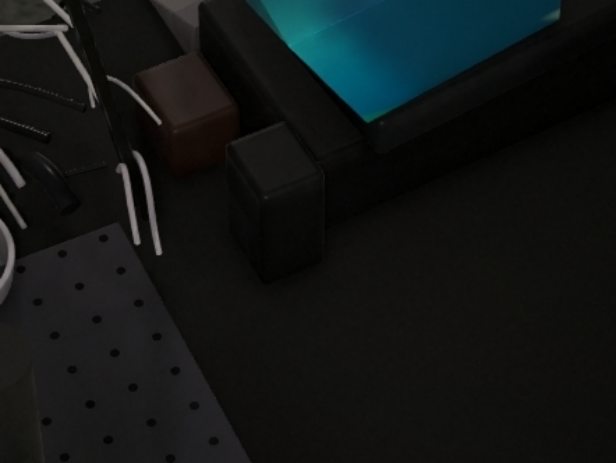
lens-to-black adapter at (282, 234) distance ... 1.42 metres
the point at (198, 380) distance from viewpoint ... 1.40 metres
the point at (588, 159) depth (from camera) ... 1.51 metres
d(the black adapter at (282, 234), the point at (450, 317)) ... 0.11 metres
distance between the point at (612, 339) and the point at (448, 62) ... 0.18 metres
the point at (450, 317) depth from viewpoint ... 1.44 metres
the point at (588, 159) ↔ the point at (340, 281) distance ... 0.17 metres
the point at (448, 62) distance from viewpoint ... 1.41 metres
